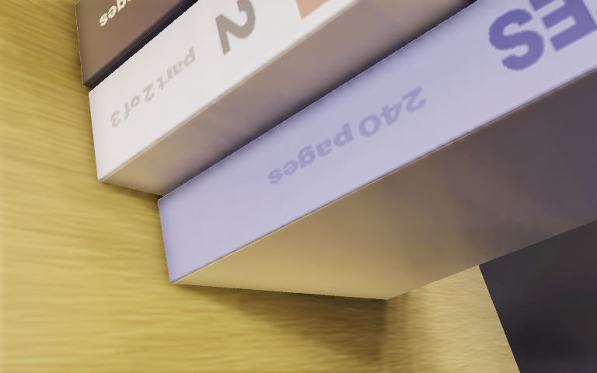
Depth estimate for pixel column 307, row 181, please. about 16.8cm
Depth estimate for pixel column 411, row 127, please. about 15.0cm
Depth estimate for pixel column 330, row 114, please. about 16.7cm
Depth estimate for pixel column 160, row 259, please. about 19.7cm
